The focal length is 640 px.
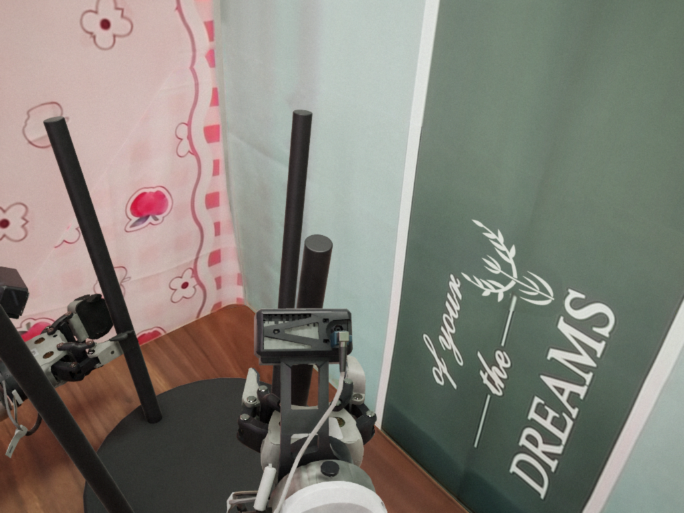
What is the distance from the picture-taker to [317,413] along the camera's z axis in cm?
43.4

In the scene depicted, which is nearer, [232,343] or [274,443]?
[274,443]

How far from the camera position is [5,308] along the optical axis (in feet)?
2.290

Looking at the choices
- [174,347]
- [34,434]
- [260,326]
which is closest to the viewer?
[260,326]

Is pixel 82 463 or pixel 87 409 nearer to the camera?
pixel 82 463

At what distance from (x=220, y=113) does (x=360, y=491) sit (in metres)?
0.678

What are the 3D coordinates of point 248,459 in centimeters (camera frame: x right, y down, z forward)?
(-12.2, 26.5, 82.8)

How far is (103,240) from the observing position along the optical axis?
2.477ft

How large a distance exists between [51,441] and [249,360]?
30.5cm

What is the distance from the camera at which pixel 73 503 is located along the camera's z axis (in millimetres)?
811

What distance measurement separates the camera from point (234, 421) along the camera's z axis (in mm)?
880

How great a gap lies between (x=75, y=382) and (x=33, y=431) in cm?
21.9

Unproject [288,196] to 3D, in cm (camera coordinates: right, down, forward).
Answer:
(-6.2, -7.1, 74.5)

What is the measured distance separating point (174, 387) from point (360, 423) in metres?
0.541

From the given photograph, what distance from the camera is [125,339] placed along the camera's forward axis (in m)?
0.767

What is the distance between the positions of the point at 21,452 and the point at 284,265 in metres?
0.454

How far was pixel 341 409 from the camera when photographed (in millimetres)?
513

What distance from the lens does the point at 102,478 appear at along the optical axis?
657mm

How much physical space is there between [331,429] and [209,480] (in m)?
0.381

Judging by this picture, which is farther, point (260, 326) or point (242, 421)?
point (242, 421)

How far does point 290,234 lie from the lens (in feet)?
2.509

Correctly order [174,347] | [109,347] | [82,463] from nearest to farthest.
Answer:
[82,463], [109,347], [174,347]

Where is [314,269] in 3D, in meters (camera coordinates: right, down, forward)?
(-0.021, 0.010, 0.490)
